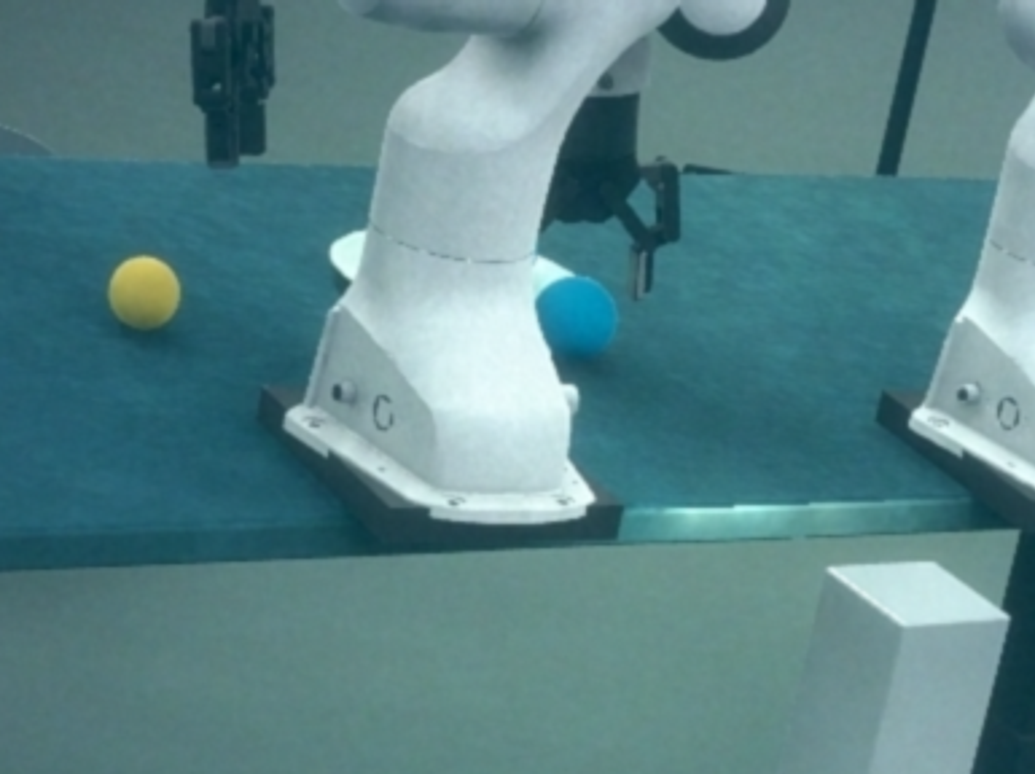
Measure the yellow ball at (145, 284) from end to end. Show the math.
Real size ≈ 5.0 cm
Endpoints: (145, 258), (145, 330)
Size in pixels = 330 − 258 = 72 px
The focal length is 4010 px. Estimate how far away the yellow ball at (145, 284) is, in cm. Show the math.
Depth = focal length × real size ÷ size in pixels = 4010 × 5.0 ÷ 72 = 278.5 cm
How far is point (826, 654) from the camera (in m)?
2.613
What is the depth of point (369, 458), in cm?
258.6
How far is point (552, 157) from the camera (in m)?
2.597
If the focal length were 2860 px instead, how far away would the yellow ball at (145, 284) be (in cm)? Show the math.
Depth = focal length × real size ÷ size in pixels = 2860 × 5.0 ÷ 72 = 198.6 cm
